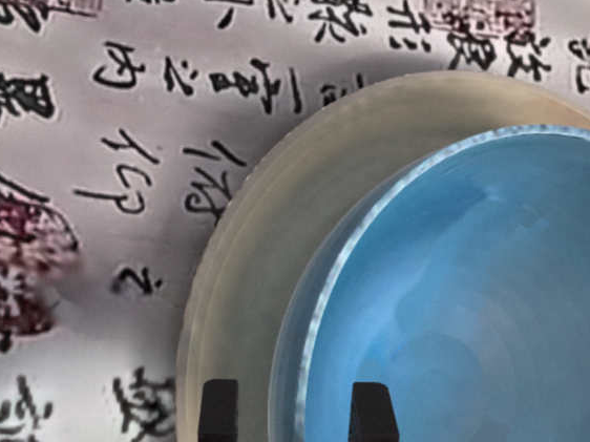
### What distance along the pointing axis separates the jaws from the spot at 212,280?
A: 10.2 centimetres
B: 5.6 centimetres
B

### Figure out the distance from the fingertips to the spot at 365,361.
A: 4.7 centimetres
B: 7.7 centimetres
B

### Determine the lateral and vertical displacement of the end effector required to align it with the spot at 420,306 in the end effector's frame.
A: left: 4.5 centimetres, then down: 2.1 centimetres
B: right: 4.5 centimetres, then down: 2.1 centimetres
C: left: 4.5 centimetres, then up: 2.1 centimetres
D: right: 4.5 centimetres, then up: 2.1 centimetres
B

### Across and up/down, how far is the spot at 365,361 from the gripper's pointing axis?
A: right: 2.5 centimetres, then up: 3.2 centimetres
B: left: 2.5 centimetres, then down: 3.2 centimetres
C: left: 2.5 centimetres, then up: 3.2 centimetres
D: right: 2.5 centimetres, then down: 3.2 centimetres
D

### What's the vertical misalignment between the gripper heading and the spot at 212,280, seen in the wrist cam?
Up: 0.3 centimetres

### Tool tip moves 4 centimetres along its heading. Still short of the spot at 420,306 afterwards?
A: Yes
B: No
A

